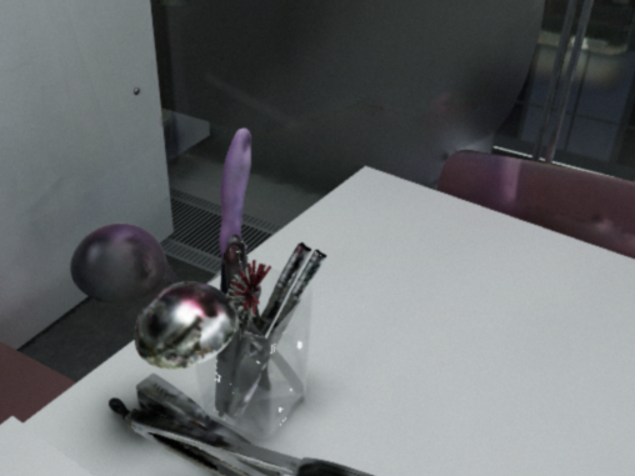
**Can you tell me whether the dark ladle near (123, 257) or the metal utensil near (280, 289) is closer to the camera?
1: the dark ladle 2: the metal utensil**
1

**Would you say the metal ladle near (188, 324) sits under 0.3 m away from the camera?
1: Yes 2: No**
2

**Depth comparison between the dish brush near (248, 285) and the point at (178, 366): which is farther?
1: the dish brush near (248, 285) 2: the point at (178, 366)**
1

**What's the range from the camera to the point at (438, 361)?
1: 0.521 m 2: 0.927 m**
2

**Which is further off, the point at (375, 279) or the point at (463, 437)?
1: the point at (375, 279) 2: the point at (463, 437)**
1

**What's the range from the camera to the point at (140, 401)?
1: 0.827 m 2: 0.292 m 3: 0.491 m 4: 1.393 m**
1

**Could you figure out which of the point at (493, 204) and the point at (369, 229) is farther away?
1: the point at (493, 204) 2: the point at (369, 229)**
1

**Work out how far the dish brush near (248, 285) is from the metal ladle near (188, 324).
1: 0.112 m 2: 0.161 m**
1

